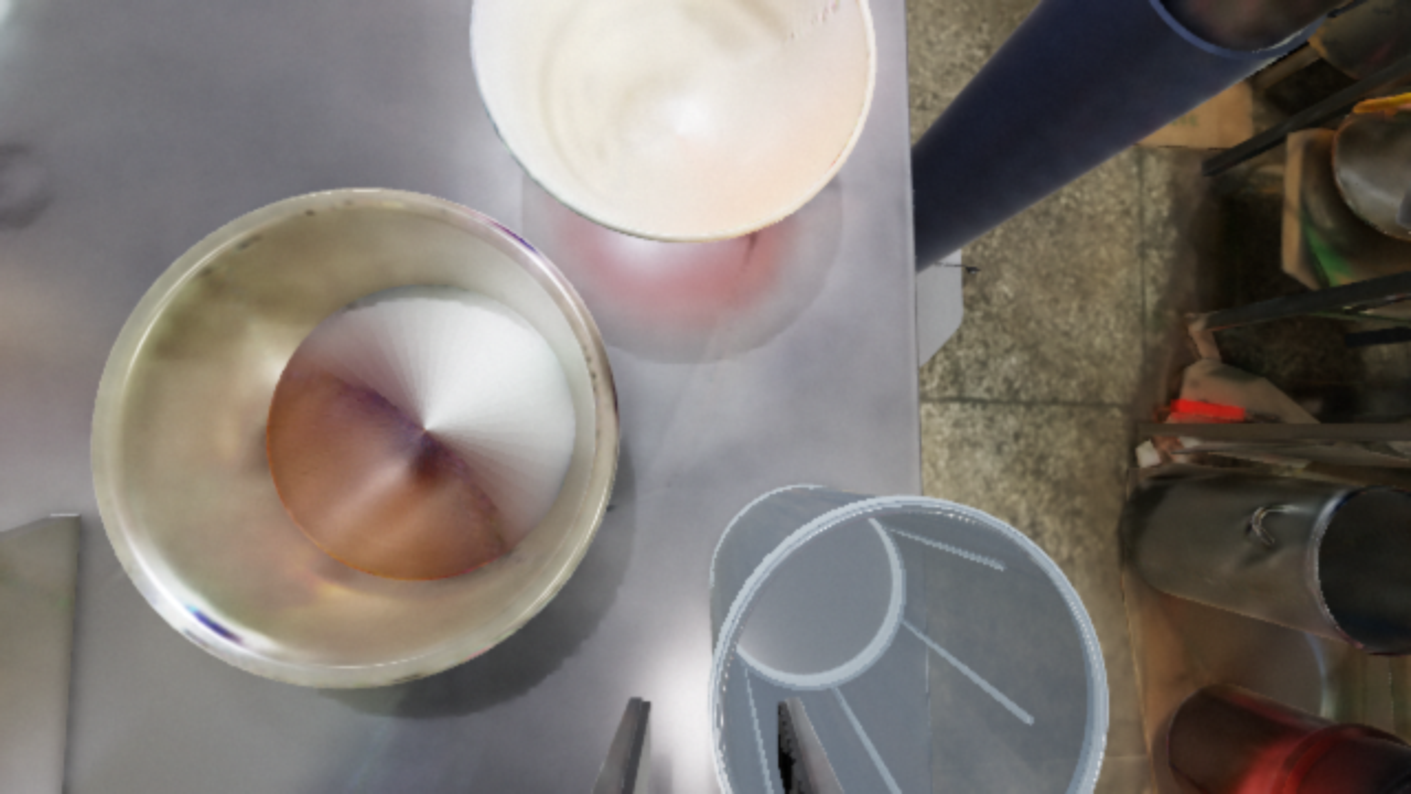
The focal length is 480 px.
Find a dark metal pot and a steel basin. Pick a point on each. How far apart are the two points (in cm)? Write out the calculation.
Dark metal pot: at (1271, 521), depth ≈ 91.3 cm
Steel basin: at (248, 488), depth ≈ 26.3 cm
Difference in the image plane ≈ 132.7 cm
Depth difference = 91.3 - 26.3 = 65.0 cm
Straight-line distance = sqrt(difference in the image plane^2 + depth difference^2) = sqrt(132.7^2 + 65.0^2) = 147.8 cm
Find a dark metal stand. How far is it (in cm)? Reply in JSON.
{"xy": [1387, 292], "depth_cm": 88.6}
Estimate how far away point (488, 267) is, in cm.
26.7
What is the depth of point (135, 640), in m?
0.290
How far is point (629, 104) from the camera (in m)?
0.315
